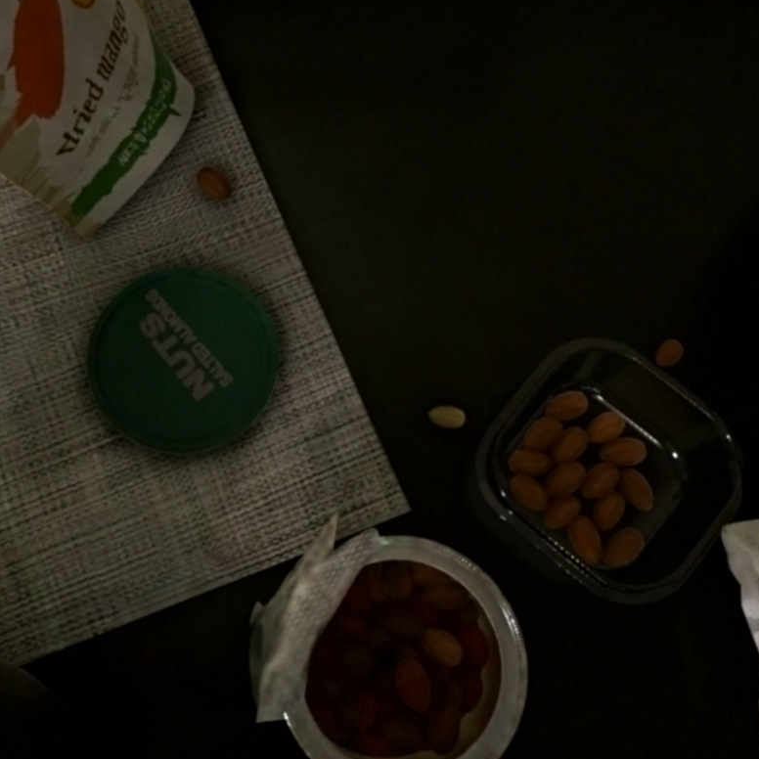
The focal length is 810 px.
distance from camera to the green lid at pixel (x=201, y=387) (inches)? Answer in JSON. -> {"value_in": 14.1}
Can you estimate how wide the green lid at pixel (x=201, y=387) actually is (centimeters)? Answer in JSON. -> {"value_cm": 8.5}
